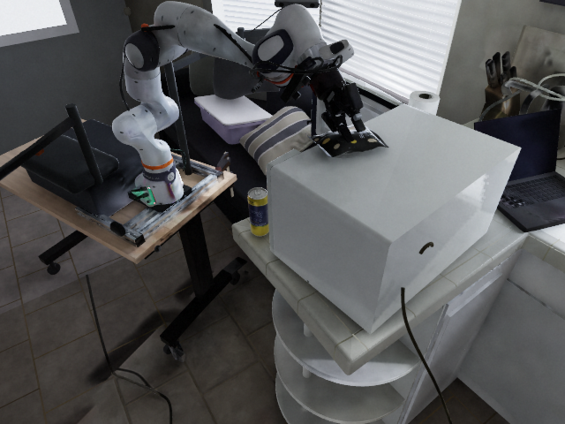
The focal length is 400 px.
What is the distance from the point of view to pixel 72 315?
6.989 feet

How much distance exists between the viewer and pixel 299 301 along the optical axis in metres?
1.033

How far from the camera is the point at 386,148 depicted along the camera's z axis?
1.011 m

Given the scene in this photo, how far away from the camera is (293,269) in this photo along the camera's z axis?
3.572ft

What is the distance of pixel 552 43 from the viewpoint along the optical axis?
61.17 inches

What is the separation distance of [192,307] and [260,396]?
51.2 cm

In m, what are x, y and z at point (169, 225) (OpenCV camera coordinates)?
(-0.442, 0.054, 1.575)

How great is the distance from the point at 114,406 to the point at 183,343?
39.6 centimetres

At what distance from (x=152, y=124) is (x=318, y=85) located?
0.700 meters

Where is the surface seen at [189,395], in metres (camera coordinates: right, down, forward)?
(-0.417, 0.820, 1.797)

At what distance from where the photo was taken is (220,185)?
1766mm

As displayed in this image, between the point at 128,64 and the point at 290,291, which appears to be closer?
the point at 290,291

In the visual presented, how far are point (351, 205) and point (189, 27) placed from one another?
0.620 m

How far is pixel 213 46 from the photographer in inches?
41.48

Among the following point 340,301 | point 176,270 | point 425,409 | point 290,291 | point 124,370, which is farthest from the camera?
point 176,270

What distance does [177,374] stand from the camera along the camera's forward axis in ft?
6.138

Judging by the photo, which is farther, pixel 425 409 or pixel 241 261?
pixel 241 261
